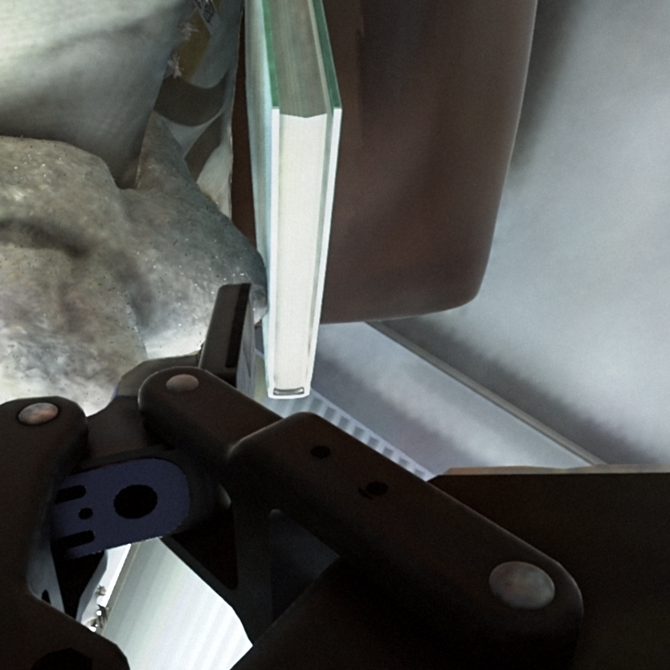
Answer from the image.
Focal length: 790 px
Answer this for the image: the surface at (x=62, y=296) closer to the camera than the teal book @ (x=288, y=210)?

Yes

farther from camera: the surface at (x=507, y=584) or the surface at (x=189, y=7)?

The surface at (x=189, y=7)

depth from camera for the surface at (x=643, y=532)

88 mm

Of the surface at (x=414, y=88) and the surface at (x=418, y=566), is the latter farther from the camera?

No

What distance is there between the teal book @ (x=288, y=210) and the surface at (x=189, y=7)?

159 mm

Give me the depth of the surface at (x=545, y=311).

856 mm

